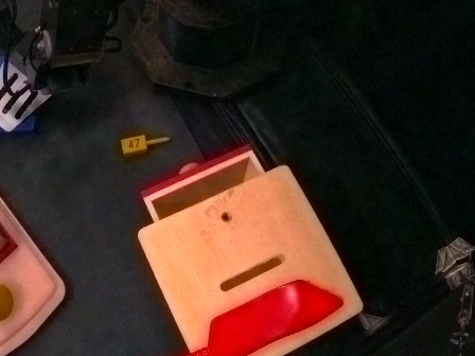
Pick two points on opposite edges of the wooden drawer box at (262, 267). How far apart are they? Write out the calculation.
Physical size ≈ 14.9 cm
Opposite edges: (171, 312), (328, 236)
Apparent size = √((328 - 171)² + (312 - 236)²) = 174 px
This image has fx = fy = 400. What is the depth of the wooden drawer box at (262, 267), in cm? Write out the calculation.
Depth = focal length × physical size / apparent size = 400 × 14.9 / 174 = 34.3 cm
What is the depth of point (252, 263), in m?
0.331
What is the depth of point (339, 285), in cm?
32.2
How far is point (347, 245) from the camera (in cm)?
44.4
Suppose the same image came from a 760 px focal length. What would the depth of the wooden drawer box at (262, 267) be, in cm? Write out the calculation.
Depth = focal length × physical size / apparent size = 760 × 14.9 / 174 = 65.1 cm
